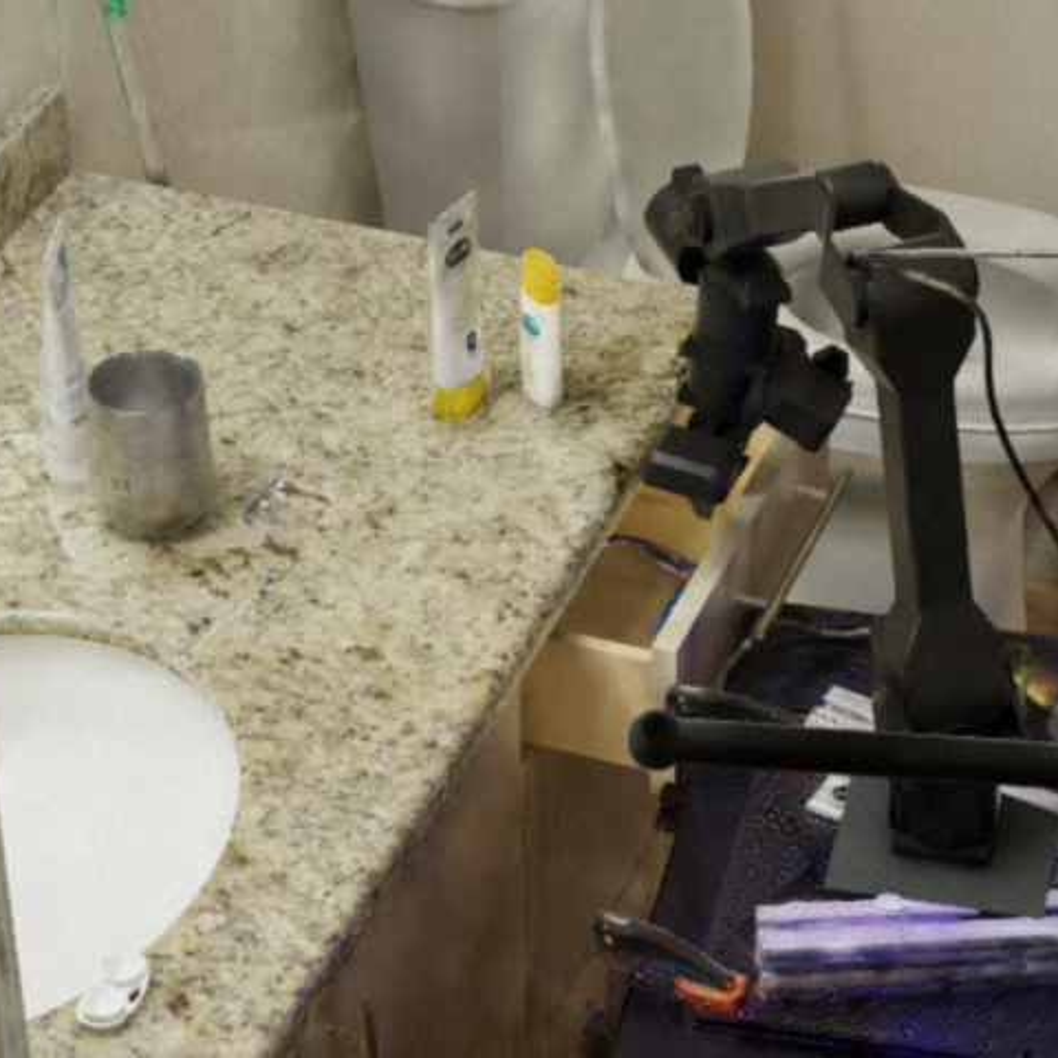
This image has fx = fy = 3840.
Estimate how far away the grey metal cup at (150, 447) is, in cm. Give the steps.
True size ~ 12.8 cm
Edge pixels: (145, 348), (156, 533)
Apparent size = sqrt((156 - 145)**2 + (533 - 348)**2) = 185 px
Distance from the camera = focal length * true size / apparent size = 3840 * 12.8 / 185 = 265.7 cm
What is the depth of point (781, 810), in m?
2.57
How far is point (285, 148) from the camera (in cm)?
347.9
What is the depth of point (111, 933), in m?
2.51
